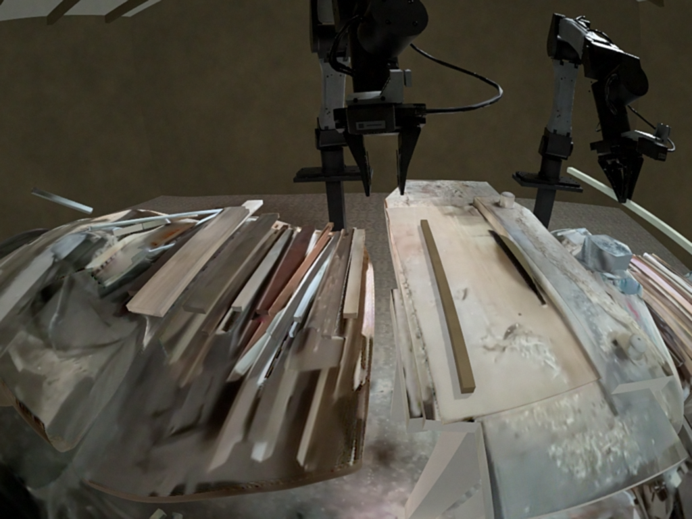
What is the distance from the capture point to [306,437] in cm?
33.7

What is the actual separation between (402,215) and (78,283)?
598 mm

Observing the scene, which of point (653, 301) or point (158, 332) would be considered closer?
point (158, 332)

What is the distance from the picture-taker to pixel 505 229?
442 millimetres

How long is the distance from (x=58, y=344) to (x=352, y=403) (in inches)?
18.00

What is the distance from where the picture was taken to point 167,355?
413mm

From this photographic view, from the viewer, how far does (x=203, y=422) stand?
1.202 ft

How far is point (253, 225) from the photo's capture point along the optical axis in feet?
2.039

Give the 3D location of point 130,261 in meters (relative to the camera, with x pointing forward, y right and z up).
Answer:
(0.487, -0.420, -0.005)

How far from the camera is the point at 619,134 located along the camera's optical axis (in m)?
0.307

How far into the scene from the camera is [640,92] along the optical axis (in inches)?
9.04

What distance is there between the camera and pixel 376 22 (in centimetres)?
21.0

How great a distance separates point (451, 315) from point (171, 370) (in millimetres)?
421

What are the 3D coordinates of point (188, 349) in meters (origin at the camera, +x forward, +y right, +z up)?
(0.426, -0.253, -0.145)

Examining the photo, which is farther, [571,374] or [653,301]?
[653,301]

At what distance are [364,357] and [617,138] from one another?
20.09 inches

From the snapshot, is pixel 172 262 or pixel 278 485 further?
pixel 172 262
